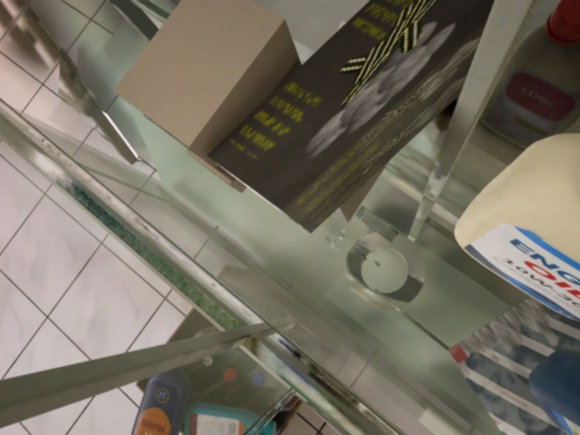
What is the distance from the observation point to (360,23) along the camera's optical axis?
0.981 ft

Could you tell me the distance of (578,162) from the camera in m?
0.177

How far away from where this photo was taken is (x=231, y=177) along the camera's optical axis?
372 mm

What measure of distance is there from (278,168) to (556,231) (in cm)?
16.8

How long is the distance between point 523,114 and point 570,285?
398 mm

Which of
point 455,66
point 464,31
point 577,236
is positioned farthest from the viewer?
point 455,66

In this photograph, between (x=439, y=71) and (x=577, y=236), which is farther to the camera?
(x=439, y=71)

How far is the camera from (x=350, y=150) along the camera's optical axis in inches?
11.41

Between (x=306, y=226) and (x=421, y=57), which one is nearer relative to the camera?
(x=421, y=57)

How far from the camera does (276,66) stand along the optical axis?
1.050 ft

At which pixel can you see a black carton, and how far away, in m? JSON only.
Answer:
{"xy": [362, 171], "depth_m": 0.352}

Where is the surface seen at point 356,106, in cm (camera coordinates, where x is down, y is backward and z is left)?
(-7.5, -28.9, -4.5)

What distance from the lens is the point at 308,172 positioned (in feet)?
0.944

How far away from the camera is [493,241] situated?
10.55 inches

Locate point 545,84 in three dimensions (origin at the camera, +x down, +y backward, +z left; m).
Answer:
(-0.152, -0.484, -0.293)

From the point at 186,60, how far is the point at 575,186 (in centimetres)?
25.2

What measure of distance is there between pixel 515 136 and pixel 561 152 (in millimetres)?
494

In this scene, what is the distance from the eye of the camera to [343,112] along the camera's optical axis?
11.42 inches
